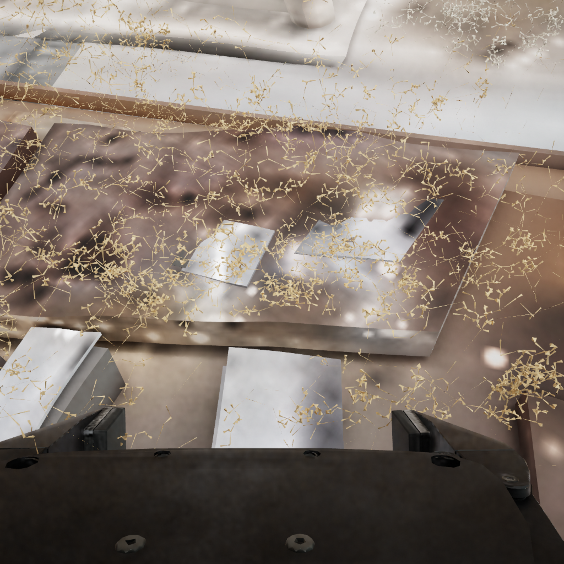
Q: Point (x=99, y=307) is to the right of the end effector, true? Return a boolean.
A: false
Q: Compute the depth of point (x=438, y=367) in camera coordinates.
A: 253 millimeters
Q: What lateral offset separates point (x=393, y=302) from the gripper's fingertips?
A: right 63 millimeters
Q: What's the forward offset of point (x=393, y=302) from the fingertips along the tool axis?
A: 79 millimeters
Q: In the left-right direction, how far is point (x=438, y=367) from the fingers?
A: right 87 millimeters
